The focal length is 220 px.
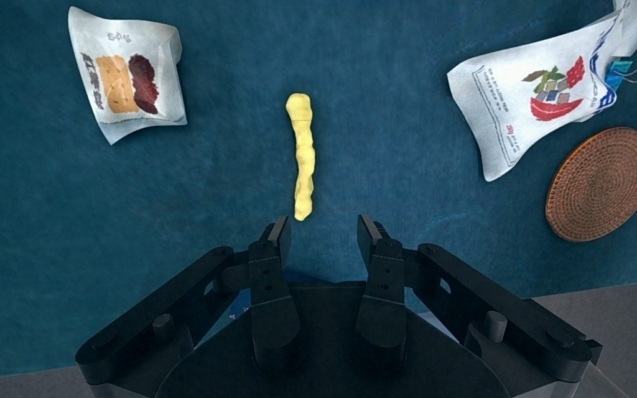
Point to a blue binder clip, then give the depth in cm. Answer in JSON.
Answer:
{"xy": [616, 73], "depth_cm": 22.8}

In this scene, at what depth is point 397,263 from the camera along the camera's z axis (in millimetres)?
85

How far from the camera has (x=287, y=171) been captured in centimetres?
25.2

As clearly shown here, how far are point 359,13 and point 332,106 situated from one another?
0.09 metres

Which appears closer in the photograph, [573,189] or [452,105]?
[452,105]

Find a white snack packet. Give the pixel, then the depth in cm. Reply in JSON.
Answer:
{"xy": [134, 68], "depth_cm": 17.8}

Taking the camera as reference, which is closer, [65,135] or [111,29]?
[111,29]

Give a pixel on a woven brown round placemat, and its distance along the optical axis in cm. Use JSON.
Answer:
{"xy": [586, 186], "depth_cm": 29.5}

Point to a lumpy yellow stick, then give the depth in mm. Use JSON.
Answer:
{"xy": [302, 209], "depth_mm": 252}

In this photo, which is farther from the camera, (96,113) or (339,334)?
(96,113)

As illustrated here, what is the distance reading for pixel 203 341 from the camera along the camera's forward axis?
11.80 inches

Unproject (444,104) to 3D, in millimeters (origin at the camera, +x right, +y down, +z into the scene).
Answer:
(143, -108, 252)

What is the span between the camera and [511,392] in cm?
5.4

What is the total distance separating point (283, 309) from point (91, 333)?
37.6 cm

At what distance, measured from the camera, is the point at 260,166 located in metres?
0.25

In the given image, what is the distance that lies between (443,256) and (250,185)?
207 mm

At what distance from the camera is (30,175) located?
22.4cm

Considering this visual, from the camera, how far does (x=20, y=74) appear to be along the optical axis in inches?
7.94

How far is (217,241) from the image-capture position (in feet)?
0.87

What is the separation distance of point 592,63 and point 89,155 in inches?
20.35

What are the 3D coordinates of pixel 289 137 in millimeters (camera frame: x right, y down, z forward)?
(-32, -68, 242)
